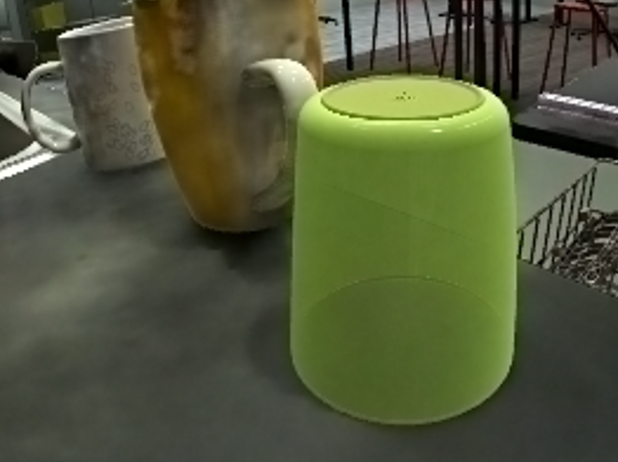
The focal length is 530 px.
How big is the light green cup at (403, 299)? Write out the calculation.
Physical size ~ 10.1 cm
Edge pixels: (403, 76), (403, 426)
Size in the image = 426 - 76 = 350 px
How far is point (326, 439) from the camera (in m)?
0.143
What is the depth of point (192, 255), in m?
0.241
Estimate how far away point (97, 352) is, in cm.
18.5
